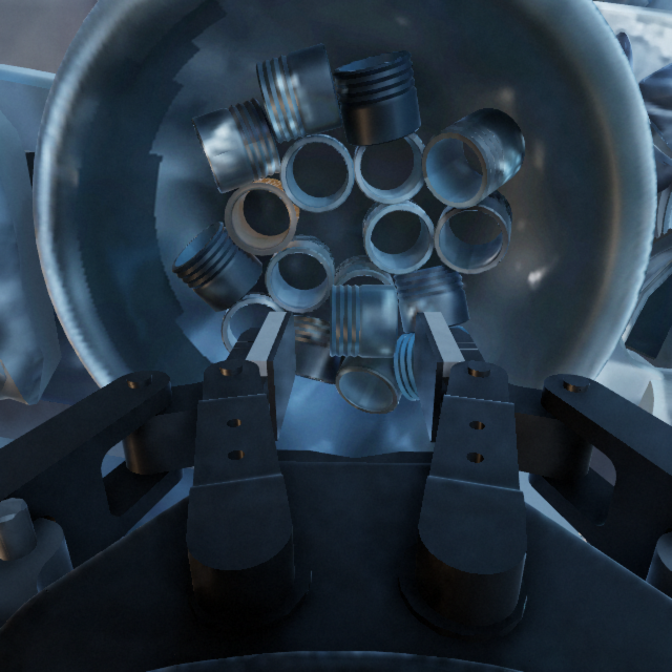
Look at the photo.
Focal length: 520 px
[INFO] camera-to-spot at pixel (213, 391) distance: 4.2 inches
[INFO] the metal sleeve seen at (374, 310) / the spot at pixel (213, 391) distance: 3.8 inches
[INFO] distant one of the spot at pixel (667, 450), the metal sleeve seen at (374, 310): the metal sleeve seen at (374, 310)
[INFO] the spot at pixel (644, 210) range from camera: 6.4 inches
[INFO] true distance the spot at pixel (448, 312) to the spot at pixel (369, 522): 5.9 inches
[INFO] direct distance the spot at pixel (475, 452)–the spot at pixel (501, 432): 0.3 inches
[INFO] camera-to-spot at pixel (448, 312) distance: 8.3 inches
